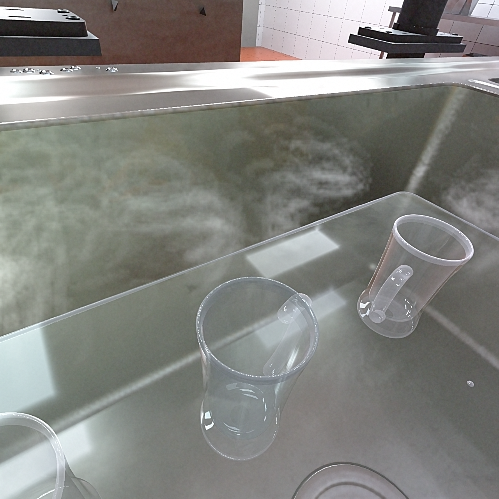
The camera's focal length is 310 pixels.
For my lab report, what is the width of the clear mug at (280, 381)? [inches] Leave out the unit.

2.9

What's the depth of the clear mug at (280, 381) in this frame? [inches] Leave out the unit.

6.6

